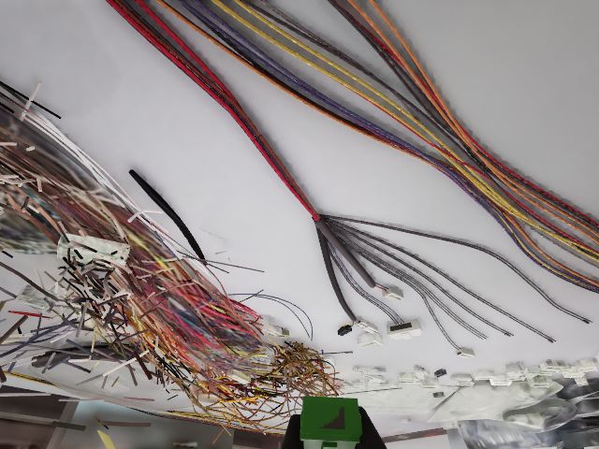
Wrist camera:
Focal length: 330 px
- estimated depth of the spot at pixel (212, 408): 38 cm
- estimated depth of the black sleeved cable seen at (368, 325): 35 cm
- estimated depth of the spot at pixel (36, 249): 26 cm
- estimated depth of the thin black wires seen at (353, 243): 25 cm
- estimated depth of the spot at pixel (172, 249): 20 cm
